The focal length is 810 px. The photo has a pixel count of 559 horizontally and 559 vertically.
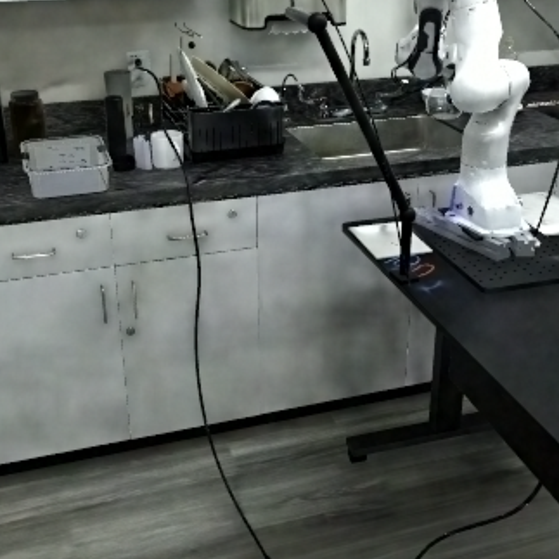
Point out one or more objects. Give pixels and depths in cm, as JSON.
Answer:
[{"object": "base cabinet door", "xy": [28, 409], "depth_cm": 225.2}, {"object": "clear plastic box", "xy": [73, 163], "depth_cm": 204.6}]

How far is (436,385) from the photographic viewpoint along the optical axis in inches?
94.00

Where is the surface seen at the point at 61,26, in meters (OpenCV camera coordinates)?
(-0.661, -0.765, 2.412)

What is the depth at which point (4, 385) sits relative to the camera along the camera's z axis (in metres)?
2.198

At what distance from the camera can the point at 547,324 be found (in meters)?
1.688

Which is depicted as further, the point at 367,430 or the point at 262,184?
the point at 367,430

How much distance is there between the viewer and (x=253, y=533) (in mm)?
2175

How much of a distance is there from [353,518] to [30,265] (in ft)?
3.607

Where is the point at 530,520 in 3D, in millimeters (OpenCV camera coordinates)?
(680, 650, 2245)

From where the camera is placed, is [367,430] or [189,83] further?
[367,430]

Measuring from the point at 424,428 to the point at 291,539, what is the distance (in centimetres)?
54.8

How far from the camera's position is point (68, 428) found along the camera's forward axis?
231.7cm

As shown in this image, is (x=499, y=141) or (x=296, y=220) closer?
(x=499, y=141)

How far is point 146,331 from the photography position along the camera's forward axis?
7.414 ft

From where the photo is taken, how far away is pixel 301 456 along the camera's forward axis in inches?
97.94

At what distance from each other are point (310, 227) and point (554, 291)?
721 mm

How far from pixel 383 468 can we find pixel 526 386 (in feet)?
3.385

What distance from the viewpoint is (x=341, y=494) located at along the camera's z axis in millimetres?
2338
